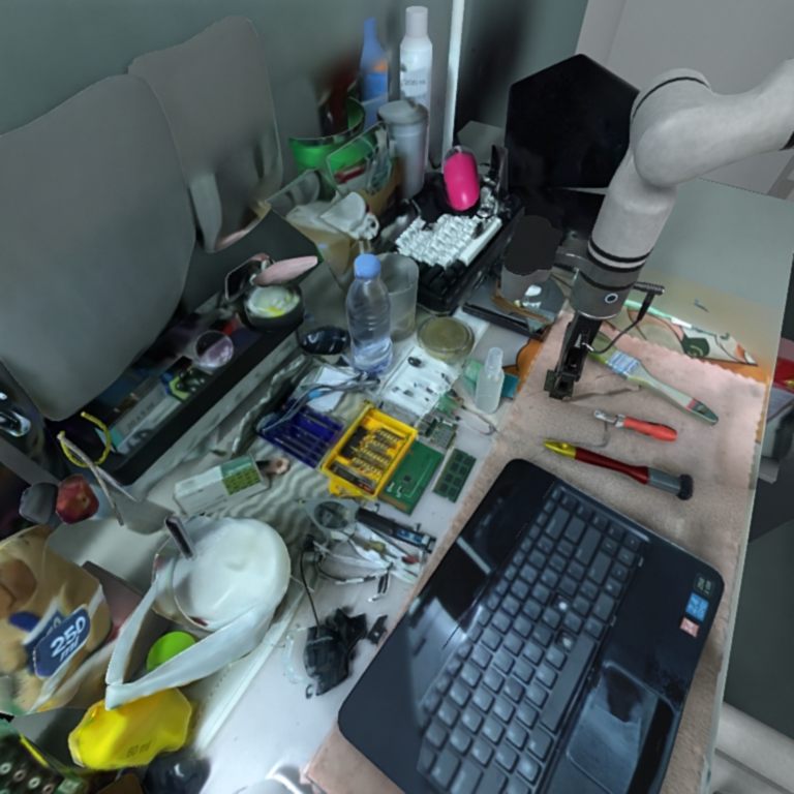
Query: How wide is the yellow bit case near x=363, y=476 where the fingers would close on it? [centimetres]
Result: Around 8.1cm.
Query: What depth does the camera see the white container near x=232, y=602 at? [centimetres]
Result: Around 38.1cm.
Query: Estimate how far from the lens the black laptop near x=524, y=613 is. [centimetres]
Result: Around 46.9cm.
Query: What is the longest dimension of the yellow bit case near x=363, y=476? [centimetres]
Result: Around 12.3cm.
